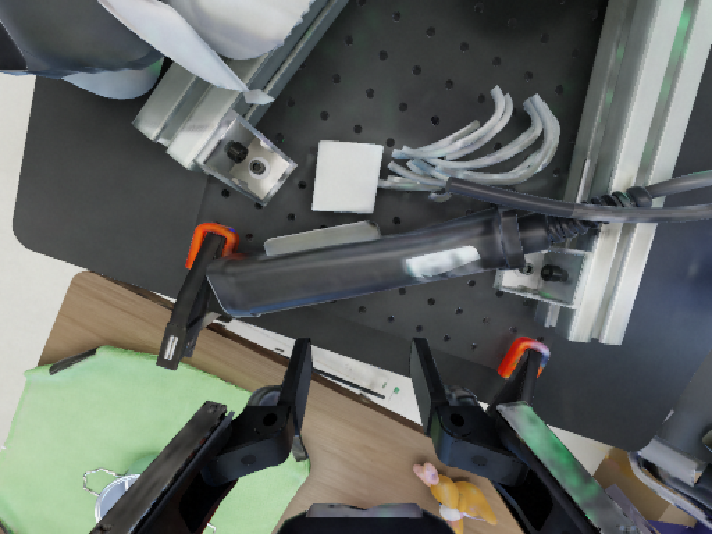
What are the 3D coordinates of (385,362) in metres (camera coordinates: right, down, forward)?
(0.027, 0.086, 0.248)

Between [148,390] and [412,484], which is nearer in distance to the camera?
[148,390]

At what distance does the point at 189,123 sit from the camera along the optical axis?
15.8cm

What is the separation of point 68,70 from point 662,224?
15.70 inches

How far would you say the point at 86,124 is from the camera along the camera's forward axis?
0.20 m

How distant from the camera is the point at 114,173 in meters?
0.21

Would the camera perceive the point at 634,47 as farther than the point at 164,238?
No

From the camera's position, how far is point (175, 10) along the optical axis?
0.12m

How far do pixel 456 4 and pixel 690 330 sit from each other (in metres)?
0.34

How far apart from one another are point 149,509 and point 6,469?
1.367ft

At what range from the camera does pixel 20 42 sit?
4.12 inches

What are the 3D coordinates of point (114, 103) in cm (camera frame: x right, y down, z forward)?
(-17.7, -12.0, 20.2)

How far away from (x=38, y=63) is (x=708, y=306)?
0.48m

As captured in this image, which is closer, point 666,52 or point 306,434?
point 666,52

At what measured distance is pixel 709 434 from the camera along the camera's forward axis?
602mm

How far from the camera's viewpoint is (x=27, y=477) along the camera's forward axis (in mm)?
293

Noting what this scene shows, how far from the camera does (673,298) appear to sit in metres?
0.24
